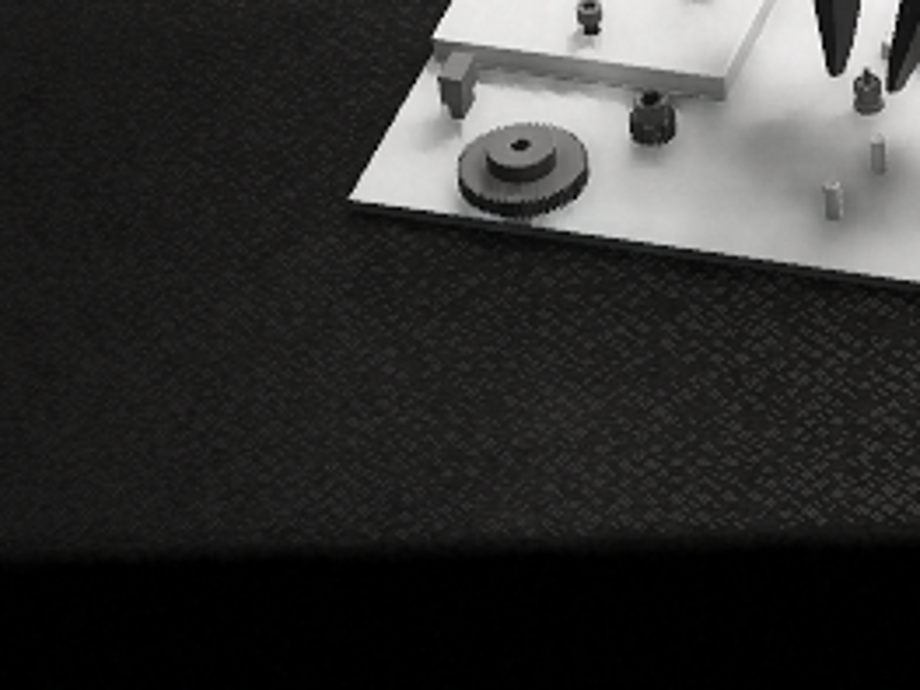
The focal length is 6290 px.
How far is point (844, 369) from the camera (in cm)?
287.9
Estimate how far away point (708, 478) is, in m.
2.821
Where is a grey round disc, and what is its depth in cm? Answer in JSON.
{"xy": [508, 166], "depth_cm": 296.9}
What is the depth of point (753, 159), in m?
2.997
